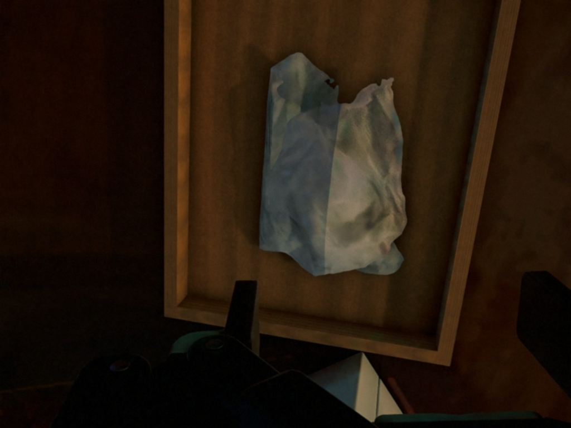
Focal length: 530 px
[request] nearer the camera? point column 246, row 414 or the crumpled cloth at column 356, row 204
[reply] point column 246, row 414
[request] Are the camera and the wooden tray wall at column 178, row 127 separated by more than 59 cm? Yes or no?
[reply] No
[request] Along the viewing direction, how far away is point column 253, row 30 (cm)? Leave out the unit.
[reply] 28.3
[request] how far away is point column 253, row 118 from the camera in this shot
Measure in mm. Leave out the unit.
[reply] 297
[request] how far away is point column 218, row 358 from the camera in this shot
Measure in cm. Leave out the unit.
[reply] 11.2
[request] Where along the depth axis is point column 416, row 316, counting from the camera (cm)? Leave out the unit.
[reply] 31.1
